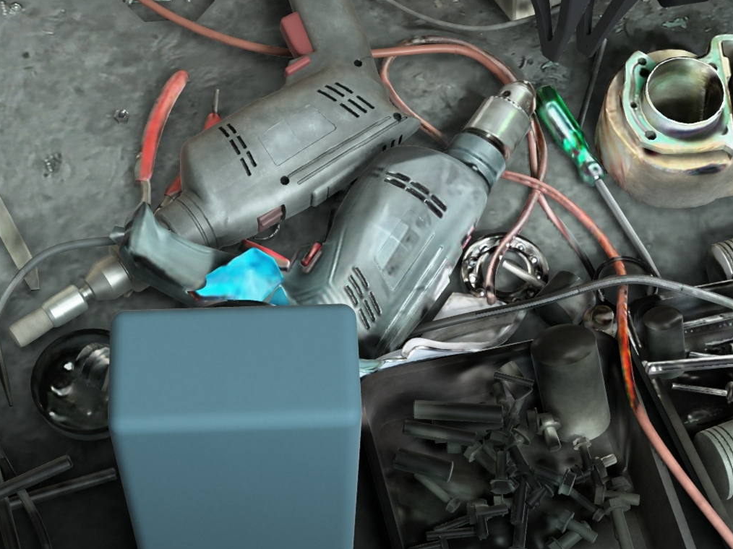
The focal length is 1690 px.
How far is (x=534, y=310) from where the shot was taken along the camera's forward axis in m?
1.162

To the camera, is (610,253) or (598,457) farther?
(610,253)

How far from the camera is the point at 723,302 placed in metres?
1.111

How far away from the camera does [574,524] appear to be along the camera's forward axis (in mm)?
1059

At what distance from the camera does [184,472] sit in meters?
0.880

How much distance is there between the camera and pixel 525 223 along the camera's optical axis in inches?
46.89

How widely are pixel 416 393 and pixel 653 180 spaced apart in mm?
228

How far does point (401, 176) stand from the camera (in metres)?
1.130

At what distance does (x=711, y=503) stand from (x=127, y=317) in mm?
402

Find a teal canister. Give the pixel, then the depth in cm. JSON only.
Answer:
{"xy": [280, 401], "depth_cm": 84.0}

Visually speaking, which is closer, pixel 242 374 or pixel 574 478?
pixel 242 374

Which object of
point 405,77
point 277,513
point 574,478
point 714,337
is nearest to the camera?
point 277,513

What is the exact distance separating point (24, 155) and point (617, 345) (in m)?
0.441

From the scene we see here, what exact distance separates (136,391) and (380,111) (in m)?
0.393

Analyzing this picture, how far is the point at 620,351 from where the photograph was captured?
3.566 feet

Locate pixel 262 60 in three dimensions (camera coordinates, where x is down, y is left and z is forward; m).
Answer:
(-0.160, 0.077, 1.257)

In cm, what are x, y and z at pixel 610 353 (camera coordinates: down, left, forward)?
(5.2, -15.9, 109.9)

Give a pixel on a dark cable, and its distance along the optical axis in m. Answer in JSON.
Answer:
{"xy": [610, 281], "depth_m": 1.117}

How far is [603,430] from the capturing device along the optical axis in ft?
3.584

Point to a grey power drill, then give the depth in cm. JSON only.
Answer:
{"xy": [412, 210], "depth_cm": 112.2}
